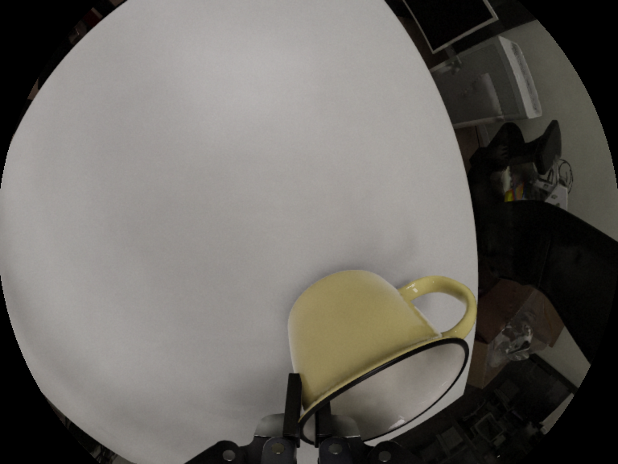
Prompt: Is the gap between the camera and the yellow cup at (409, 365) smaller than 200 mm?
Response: Yes

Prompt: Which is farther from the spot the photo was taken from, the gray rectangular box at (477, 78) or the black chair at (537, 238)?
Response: The gray rectangular box

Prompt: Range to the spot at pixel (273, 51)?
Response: Roughly 107 mm

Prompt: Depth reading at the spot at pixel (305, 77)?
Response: Roughly 116 mm

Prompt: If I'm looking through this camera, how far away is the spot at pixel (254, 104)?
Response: Roughly 116 mm

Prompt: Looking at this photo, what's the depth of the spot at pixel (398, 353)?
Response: Roughly 63 mm

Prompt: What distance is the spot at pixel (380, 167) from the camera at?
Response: Roughly 140 mm

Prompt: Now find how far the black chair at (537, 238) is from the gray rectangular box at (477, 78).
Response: Roughly 729 mm

